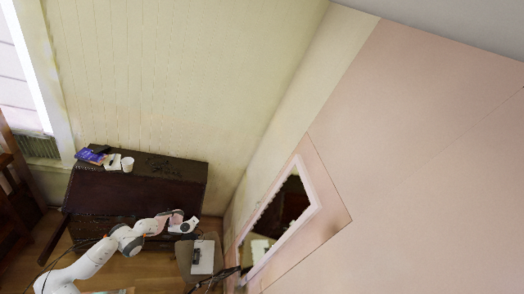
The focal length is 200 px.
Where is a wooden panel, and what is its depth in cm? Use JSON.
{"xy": [101, 187], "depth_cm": 155.6}
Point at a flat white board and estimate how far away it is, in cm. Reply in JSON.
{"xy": [208, 246], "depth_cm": 199.8}
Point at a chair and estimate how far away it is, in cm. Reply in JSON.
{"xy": [182, 254], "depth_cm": 186.8}
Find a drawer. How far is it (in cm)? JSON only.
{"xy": [83, 226], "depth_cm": 164.2}
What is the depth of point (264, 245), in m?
1.447
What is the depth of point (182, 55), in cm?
137.3
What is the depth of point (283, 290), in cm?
115.4
